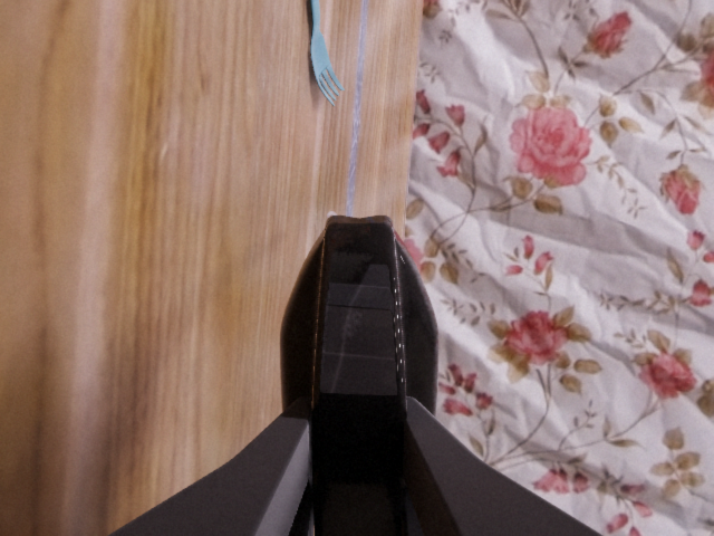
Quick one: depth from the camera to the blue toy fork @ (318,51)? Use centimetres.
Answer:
29.8 centimeters
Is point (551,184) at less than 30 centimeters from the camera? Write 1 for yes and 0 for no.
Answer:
0
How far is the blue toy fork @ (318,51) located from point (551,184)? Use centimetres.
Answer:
39.0 centimeters
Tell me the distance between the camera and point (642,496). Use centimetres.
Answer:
62.9 centimeters
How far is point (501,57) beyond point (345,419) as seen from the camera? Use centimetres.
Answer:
55.1 centimeters
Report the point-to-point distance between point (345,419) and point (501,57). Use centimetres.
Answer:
62.0 centimeters
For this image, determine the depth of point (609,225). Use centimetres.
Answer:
61.2 centimeters
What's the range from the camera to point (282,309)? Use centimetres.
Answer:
28.4 centimeters
